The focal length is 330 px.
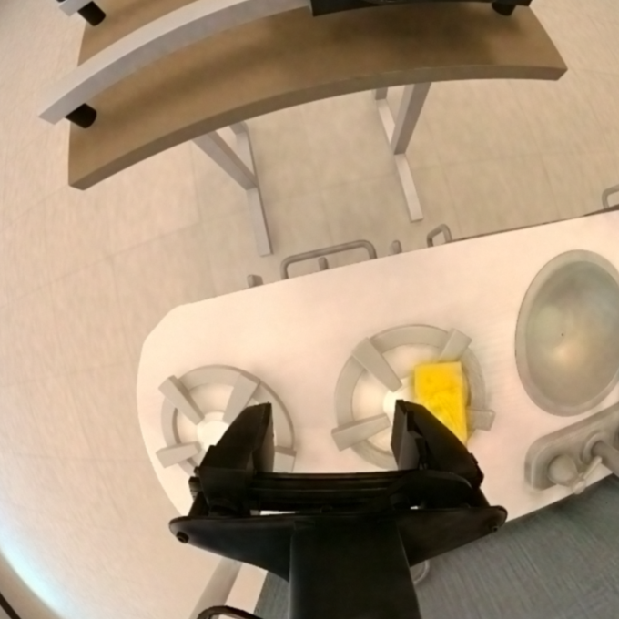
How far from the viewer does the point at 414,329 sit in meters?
0.253

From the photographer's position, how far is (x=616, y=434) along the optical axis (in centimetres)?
22.4

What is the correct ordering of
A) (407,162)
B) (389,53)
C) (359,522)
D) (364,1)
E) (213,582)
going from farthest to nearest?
(407,162) > (213,582) > (389,53) > (364,1) > (359,522)

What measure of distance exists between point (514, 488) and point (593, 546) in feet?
0.365

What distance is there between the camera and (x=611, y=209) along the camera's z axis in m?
0.266

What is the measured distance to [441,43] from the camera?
160mm

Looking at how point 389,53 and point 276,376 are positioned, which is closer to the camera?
point 389,53

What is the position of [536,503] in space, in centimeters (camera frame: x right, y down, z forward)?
(24.1, 20.9, 25.2)

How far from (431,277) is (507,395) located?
13.0 centimetres

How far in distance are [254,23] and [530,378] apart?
1.206 feet

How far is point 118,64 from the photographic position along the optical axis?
145 millimetres

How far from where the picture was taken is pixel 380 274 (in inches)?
10.31

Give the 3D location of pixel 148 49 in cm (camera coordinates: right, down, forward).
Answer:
(-10.1, -16.1, 14.4)

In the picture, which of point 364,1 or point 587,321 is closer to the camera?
point 364,1

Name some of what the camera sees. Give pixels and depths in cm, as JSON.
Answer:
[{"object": "sink bowl", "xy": [568, 364], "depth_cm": 28.5}, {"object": "tap handle", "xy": [563, 466], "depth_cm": 21.7}]

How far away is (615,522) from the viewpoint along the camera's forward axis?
0.572 feet

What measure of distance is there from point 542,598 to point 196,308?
39.7cm

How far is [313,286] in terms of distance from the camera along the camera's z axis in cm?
26.9
